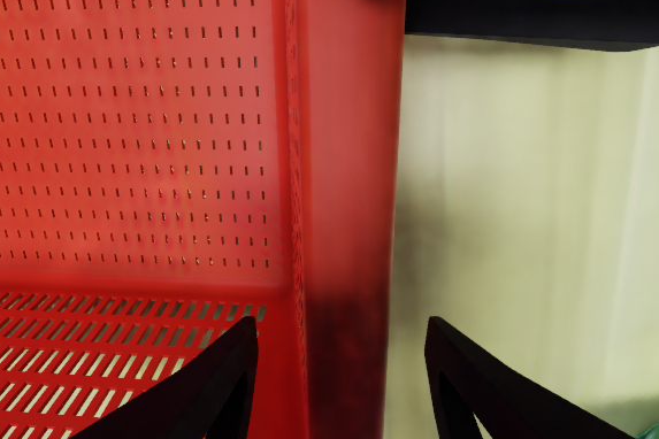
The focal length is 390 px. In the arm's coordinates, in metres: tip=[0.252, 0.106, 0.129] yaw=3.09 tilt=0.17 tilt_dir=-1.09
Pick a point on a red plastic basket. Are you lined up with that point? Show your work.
Red plastic basket: at (2, 85)
Spot straight below the gripper: (352, 232)
Error right in the picture ≈ -0.163 m
Error up in the picture ≈ 0.070 m
Picture right, in the arm's axes = (cos(yaw), sin(yaw)) = (cos(3.09), sin(3.09)) = (-0.999, 0.052)
Picture up, in the arm's axes = (-sin(yaw), cos(yaw)) = (-0.052, -0.999)
Move = error right × picture right + error up × picture up = -0.163 × (-0.999, 0.052) + 0.070 × (-0.052, -0.999) = (0.159, -0.078) m
Target = tip + move = (0.252, 0.106) + (0.159, -0.078) = (0.411, 0.028) m
Length of the move = √(0.159² + (-0.078)²) = 0.177 m
Lined up (within 0.02 m)? 0.177 ≥ 0.02, so no
